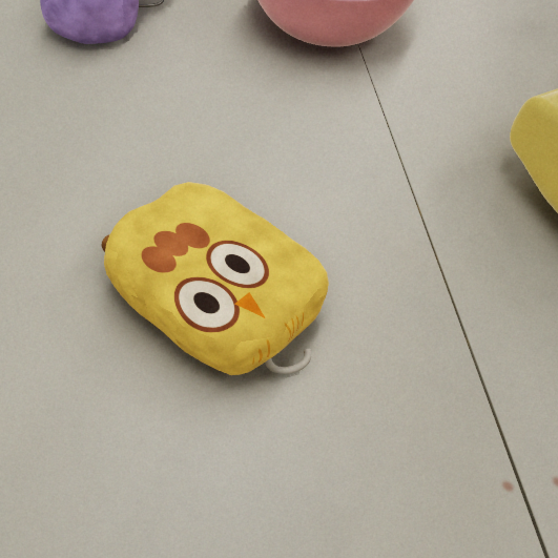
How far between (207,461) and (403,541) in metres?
0.092

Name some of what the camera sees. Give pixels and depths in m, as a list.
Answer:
- yellow plush toy (245, 287): 0.256 m

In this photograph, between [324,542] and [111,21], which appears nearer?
[324,542]

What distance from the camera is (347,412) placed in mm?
269

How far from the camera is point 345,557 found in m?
0.234

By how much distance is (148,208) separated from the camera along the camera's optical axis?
27.9cm

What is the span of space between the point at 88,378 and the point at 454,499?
18.1 centimetres

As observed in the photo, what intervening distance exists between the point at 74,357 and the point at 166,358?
0.046 m

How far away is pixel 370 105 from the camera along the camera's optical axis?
395mm

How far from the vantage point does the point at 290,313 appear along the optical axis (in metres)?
0.257

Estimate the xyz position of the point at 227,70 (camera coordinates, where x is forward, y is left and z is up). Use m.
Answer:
(0.404, 0.038, 0.150)

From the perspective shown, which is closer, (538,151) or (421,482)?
(421,482)

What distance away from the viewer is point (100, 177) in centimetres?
33.9

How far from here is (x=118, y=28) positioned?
0.402m

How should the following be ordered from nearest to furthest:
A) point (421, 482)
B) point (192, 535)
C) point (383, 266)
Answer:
point (192, 535), point (421, 482), point (383, 266)

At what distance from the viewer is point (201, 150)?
0.358 m

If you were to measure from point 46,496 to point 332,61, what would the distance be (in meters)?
0.345

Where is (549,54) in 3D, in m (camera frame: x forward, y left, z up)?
(0.445, -0.209, 0.174)
